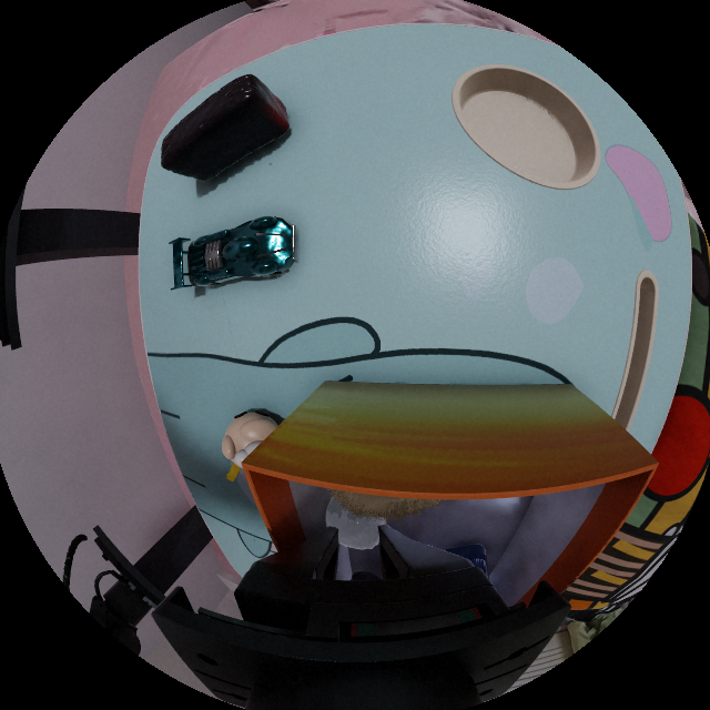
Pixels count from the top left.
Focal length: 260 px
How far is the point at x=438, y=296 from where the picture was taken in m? about 0.10 m
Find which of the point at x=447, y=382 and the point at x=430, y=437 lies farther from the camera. the point at x=447, y=382
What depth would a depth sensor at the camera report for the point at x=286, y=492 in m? about 0.08 m
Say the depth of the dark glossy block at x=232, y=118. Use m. about 0.07 m
